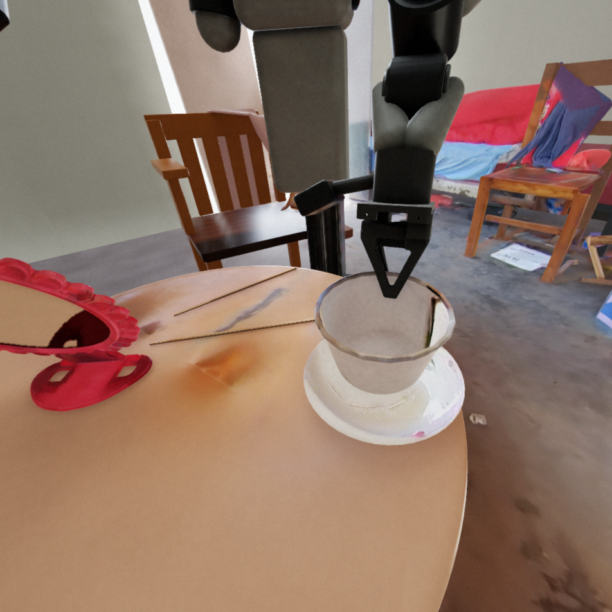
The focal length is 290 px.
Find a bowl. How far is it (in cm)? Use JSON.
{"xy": [381, 348], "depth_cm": 32.9}
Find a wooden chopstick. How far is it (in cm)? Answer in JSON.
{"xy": [164, 341], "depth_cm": 41.8}
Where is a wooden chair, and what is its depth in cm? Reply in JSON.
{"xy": [502, 187], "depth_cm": 149.9}
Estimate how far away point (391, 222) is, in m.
0.317
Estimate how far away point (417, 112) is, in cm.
25.9
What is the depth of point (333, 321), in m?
0.309
